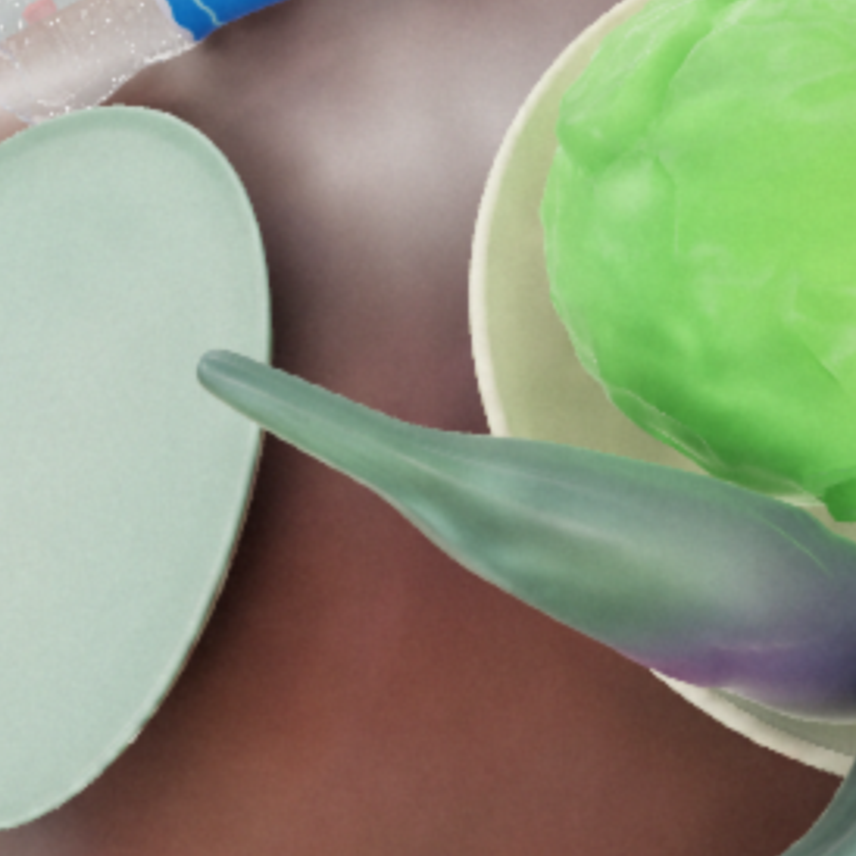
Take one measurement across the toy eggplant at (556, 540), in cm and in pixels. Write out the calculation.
True size ~ 1.7 cm
Edge pixels: (534, 607), (587, 448)
Apparent size = sqrt((587 - 534)**2 + (607 - 448)**2) = 168 px
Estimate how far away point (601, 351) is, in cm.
9.8
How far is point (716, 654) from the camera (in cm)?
7.3
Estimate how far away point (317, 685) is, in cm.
16.1
